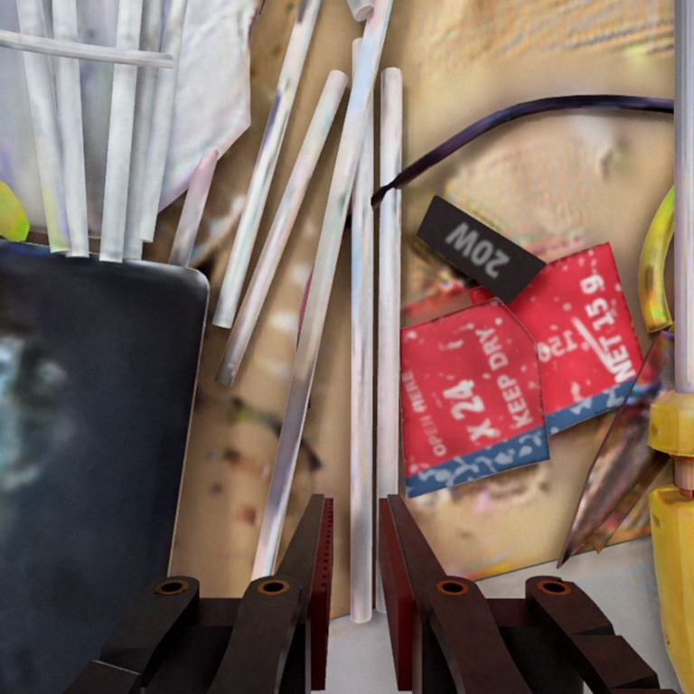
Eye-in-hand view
(1) how far away is the white glue stick seen at 364,304 from the camera in this shot
Round it.
Solution: 19cm.
(2) How far back from the lens is the red packet seen at 494,386? Round it.
Solution: 19cm.
(3) What's the distance from my viewpoint to the spot at pixel 198,286? Round it.
Solution: 18cm.
(4) What is the direct line distance between the white glue stick seen at 364,304 and the spot at pixel 166,87? Round it.
Solution: 10cm.
